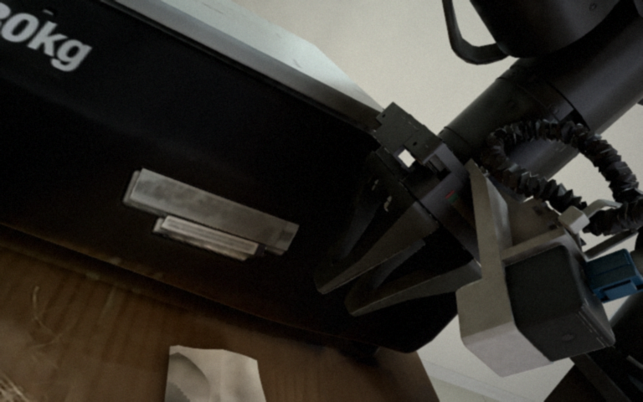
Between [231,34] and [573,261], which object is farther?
[231,34]

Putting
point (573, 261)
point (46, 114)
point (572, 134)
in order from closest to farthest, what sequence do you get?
point (573, 261), point (572, 134), point (46, 114)

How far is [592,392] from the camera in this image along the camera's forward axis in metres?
0.403

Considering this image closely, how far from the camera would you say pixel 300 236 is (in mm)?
368

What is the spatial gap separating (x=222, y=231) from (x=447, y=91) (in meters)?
1.823

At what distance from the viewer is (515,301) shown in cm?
18.4

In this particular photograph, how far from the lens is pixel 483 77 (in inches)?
79.44

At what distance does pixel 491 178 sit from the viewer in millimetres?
242

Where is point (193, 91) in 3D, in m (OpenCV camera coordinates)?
(-0.080, -0.069, 0.315)

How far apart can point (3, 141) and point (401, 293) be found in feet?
0.851

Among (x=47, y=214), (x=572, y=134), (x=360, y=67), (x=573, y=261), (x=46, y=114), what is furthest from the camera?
(x=360, y=67)

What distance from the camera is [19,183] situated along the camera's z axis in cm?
32.4

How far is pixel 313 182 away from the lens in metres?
0.350

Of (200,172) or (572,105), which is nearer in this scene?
(572,105)

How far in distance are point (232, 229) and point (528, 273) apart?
0.220 meters

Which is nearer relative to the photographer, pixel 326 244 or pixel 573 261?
pixel 573 261

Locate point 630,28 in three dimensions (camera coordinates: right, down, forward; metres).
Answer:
(0.141, -0.078, 0.228)

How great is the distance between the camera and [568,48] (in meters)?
0.237

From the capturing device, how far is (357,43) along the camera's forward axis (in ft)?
6.244

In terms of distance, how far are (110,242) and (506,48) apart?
28.1 cm

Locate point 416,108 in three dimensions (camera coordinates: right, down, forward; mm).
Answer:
(385, -375, 2031)

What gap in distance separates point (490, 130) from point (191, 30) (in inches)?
7.28

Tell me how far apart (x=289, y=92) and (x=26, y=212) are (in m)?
0.192
